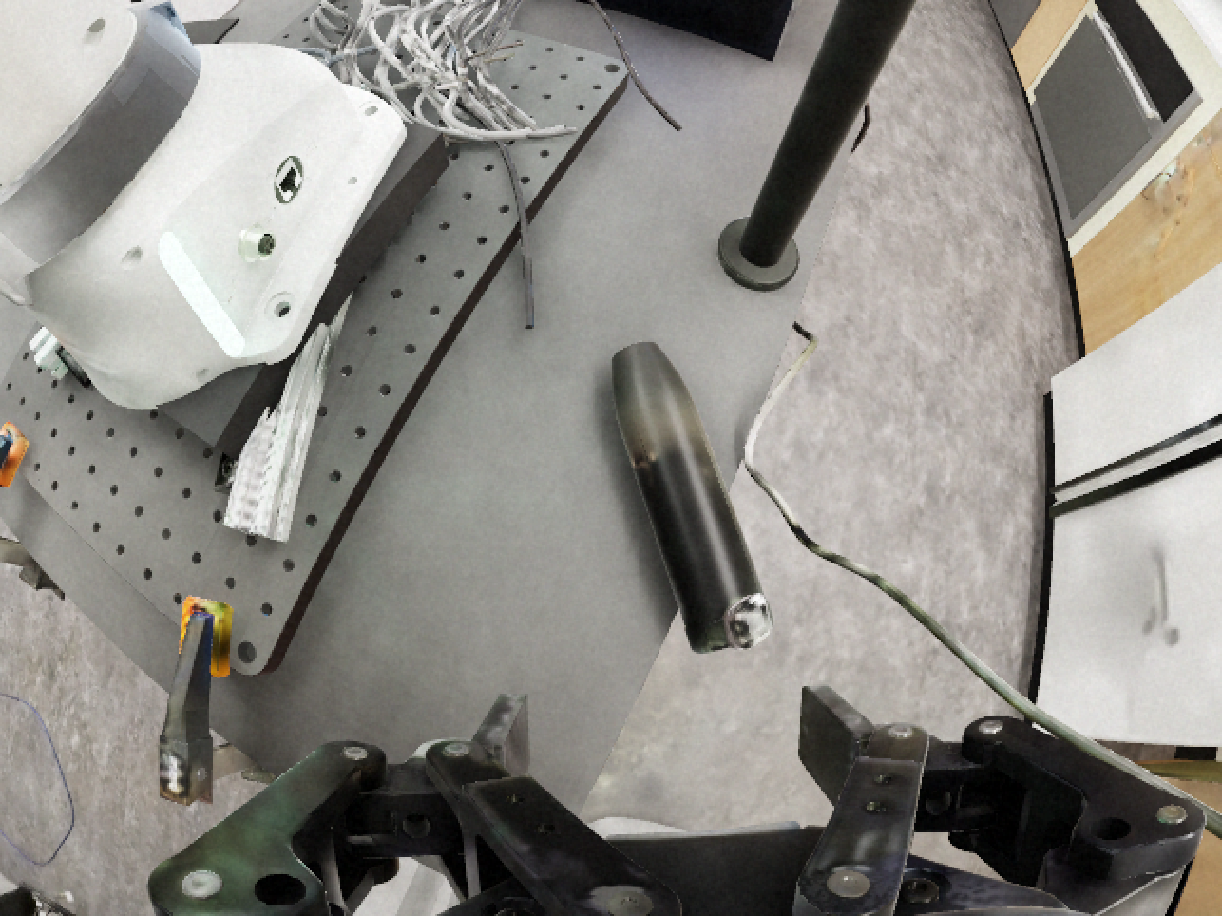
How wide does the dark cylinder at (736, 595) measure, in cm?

3.8 centimetres

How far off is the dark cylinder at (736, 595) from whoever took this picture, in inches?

9.8 inches

